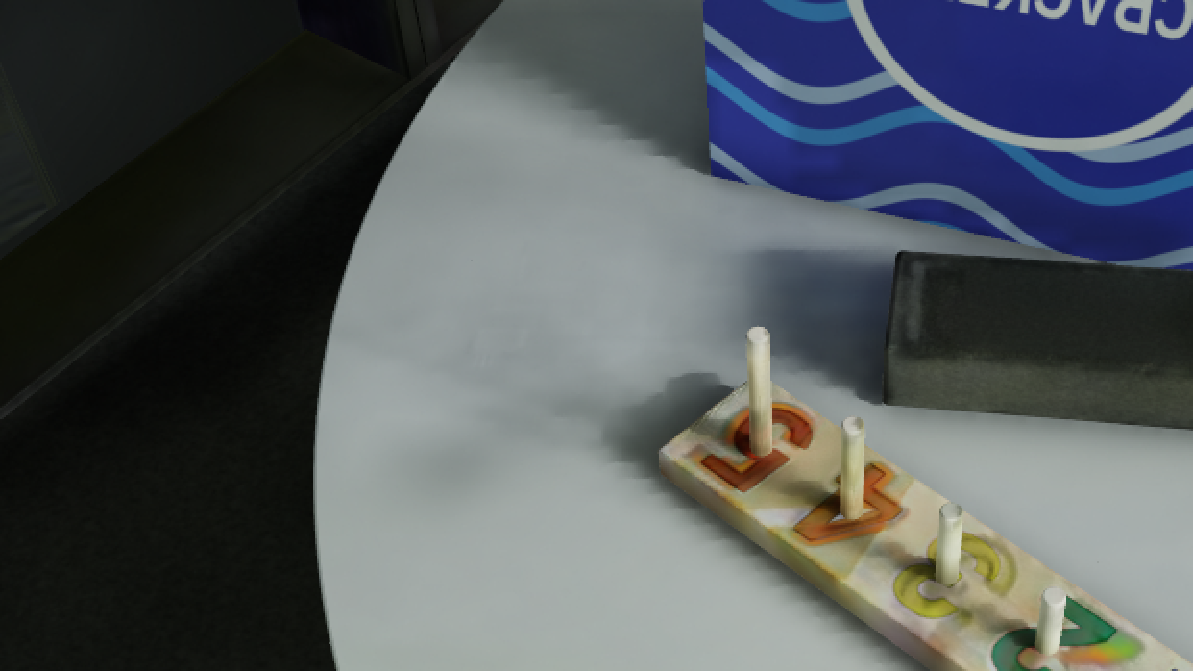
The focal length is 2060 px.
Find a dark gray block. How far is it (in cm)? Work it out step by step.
Position in the image: (1101, 345)
Opposite edges: (1070, 418), (1082, 263)
Span in pixels = sqrt((1082 - 1070)^2 + (418 - 263)^2) = 155 px
True span ≈ 5.5 cm
Distance = focal length * true span / span in pixels = 2060 * 5.5 / 155 = 73.1 cm
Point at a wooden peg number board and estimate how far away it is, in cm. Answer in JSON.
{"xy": [1044, 662], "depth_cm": 62.9}
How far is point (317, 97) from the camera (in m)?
2.49
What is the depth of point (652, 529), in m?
0.69
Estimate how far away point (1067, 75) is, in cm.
69.8
